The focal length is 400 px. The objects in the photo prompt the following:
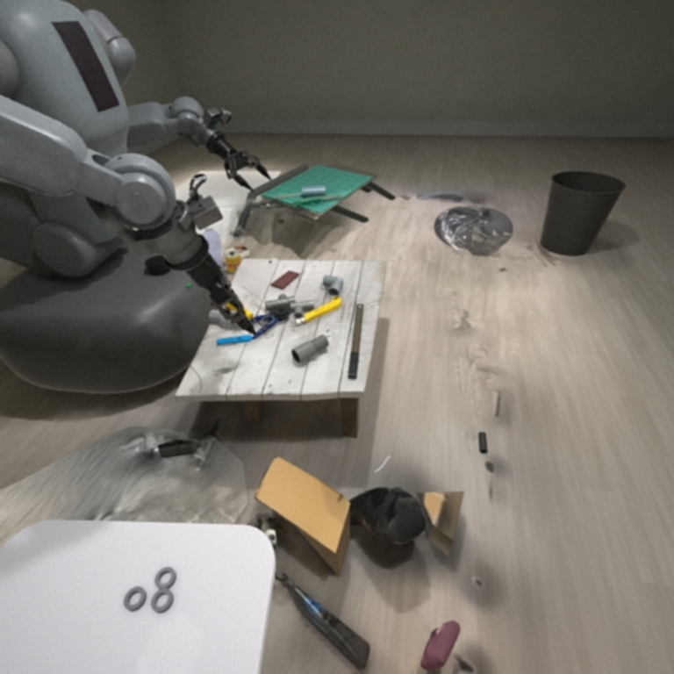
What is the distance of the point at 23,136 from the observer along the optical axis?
423 mm

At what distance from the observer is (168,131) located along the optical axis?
1.177 metres

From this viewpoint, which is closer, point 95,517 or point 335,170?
point 95,517

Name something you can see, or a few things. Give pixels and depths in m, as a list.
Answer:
- green cutting mat (342, 184): 1.653 m
- black bag (370, 506): 0.709 m
- cardboard box (320, 503): 0.692 m
- gray pipe fitting (311, 350): 0.831 m

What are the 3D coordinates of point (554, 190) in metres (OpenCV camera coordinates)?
(0.827, -0.556, 1.515)

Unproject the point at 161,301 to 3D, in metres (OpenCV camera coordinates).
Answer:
(-0.435, -0.088, 0.988)

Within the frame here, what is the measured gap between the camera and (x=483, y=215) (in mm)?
1713

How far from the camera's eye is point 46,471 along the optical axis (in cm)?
88.2

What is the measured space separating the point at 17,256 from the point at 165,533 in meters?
0.886

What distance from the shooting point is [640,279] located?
1450 mm

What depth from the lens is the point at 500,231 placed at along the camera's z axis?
1.577 m

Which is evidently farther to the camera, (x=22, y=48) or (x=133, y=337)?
(x=133, y=337)

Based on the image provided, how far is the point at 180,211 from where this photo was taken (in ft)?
1.890

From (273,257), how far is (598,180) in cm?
133.3

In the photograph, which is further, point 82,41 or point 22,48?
point 82,41

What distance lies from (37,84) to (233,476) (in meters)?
0.838

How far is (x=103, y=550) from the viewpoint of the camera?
22.23 inches

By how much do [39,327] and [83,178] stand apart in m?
0.625
